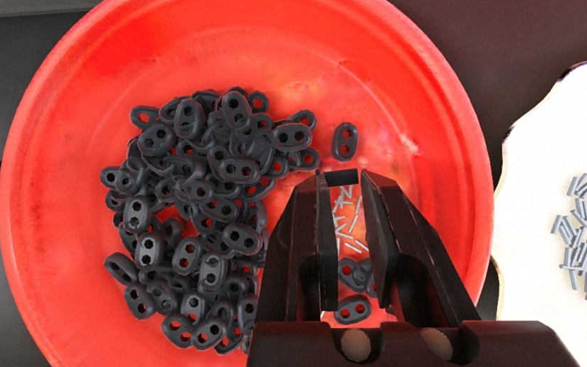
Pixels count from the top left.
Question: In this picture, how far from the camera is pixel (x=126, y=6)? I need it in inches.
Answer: 5.1 inches

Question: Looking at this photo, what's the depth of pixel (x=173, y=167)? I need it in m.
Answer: 0.139 meters

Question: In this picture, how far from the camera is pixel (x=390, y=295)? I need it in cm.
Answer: 6.5 centimeters

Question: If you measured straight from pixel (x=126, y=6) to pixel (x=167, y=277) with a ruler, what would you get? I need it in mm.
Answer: 139 millimeters

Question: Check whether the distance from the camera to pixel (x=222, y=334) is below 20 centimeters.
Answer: Yes

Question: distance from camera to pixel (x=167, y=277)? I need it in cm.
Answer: 13.8 centimeters

